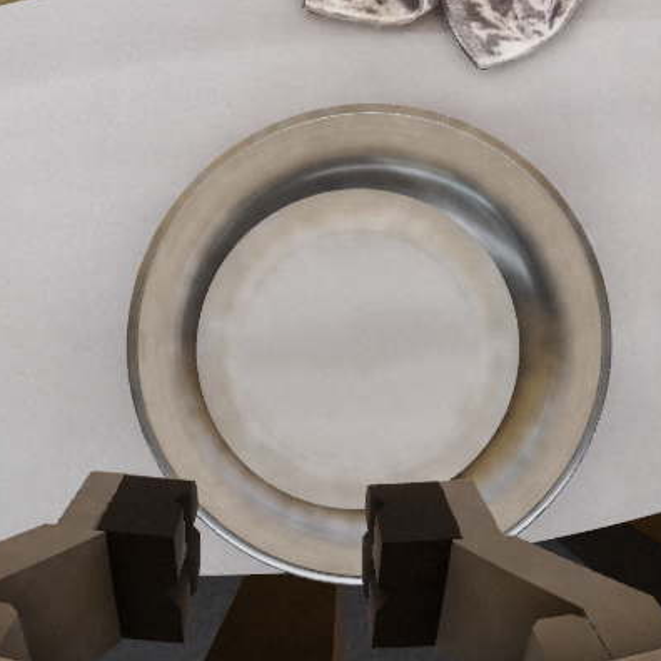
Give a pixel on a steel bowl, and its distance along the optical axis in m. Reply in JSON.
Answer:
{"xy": [406, 164], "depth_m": 0.424}

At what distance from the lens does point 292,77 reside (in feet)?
1.484

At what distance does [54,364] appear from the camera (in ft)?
1.478

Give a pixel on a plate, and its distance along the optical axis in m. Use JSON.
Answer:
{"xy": [386, 341], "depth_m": 0.416}

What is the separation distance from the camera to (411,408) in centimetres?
41.4

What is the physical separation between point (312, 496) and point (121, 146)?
0.299 m

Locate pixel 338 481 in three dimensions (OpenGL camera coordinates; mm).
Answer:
(5, -102, -417)

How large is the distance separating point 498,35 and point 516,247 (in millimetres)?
173

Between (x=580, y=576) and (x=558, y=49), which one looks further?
(x=558, y=49)

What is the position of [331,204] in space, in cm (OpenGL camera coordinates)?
(0.1, 8.8, -43.2)

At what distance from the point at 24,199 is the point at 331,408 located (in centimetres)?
29.2

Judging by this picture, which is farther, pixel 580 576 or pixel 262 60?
pixel 262 60

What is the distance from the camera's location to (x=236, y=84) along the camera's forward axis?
0.453m

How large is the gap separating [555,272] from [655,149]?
0.498ft

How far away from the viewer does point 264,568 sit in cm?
44.3

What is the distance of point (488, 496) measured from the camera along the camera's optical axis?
0.411 metres

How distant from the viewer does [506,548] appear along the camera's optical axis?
68mm

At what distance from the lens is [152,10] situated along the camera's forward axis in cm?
45.7

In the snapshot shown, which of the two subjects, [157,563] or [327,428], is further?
[327,428]
